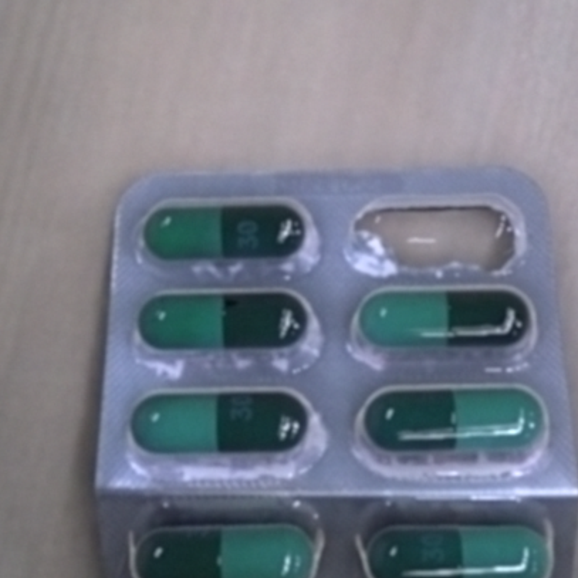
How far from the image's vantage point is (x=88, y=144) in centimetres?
14.6

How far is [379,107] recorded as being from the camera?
0.145m

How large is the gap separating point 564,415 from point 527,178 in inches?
1.26

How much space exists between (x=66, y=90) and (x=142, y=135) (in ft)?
0.040

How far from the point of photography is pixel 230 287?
13.8cm

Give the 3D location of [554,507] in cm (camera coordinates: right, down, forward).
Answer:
(3.1, 2.5, 12.7)

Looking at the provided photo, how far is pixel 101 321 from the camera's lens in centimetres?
14.6

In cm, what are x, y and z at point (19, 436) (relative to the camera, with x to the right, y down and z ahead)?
(-3.6, 2.0, 14.6)

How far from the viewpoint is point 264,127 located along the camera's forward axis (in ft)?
0.477

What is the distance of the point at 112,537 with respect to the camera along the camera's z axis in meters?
0.130

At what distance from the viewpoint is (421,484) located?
126mm

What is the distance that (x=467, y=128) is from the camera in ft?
0.476
